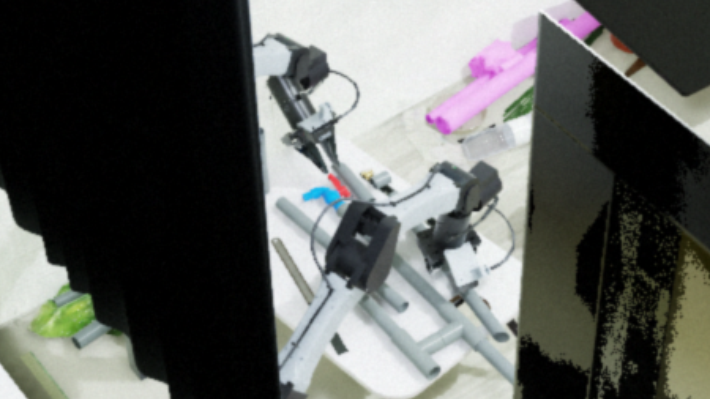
**closer to camera: the surface at (511, 284) or the water bottle at pixel (516, 128)?
A) the water bottle at pixel (516, 128) B) the surface at (511, 284)**
B

**closer to camera: the pink paper rolls at pixel (493, 76) or the grey pipe at pixel (376, 314)?
A) the grey pipe B) the pink paper rolls**
A

**closer to camera: the surface at (459, 253) or the surface at (576, 372)?
A) the surface at (459, 253) B) the surface at (576, 372)**
B

**closer to camera: the surface at (601, 44) or the surface at (97, 30)?
A) the surface at (601, 44) B) the surface at (97, 30)**
B

**closer to camera: the saw blade at pixel (276, 246) or the surface at (2, 32)?
A) the saw blade at pixel (276, 246) B) the surface at (2, 32)**
B

**what depth is the surface at (706, 54) at
A) 3.66m B) 2.29m**
A

